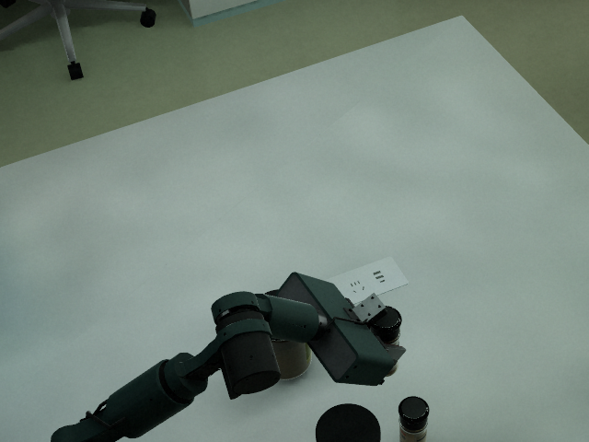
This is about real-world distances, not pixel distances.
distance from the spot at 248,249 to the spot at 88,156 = 0.41m
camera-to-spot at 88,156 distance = 1.85m
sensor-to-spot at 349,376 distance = 1.10m
